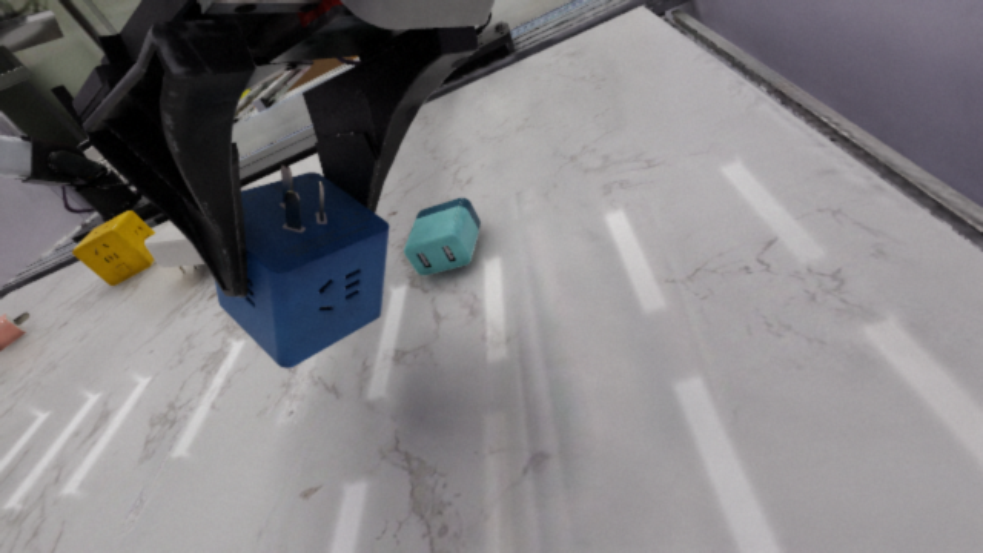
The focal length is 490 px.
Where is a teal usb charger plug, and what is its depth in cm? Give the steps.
Pixel: (435, 245)
Edge pixels: (405, 246), (480, 226)
Span in pixels = sqrt((480 - 405)**2 + (246 - 226)**2) = 78 px
True span ~ 5.3 cm
Depth = focal length * true span / span in pixels = 490 * 5.3 / 78 = 33.3 cm
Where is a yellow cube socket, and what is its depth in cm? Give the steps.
Pixel: (122, 249)
Edge pixels: (98, 227), (142, 271)
Span in pixels = sqrt((142 - 98)**2 + (271 - 227)**2) = 62 px
True span ~ 7.4 cm
Depth = focal length * true span / span in pixels = 490 * 7.4 / 62 = 58.5 cm
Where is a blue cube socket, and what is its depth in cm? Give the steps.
Pixel: (314, 231)
Edge pixels: (278, 365), (331, 181)
Span in pixels = sqrt((331 - 278)**2 + (365 - 181)**2) = 191 px
True span ~ 9.0 cm
Depth = focal length * true span / span in pixels = 490 * 9.0 / 191 = 23.1 cm
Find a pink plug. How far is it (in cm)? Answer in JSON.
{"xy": [13, 329], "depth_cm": 60.3}
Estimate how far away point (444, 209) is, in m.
0.327
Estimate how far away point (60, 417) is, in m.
0.396
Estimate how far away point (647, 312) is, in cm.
22.5
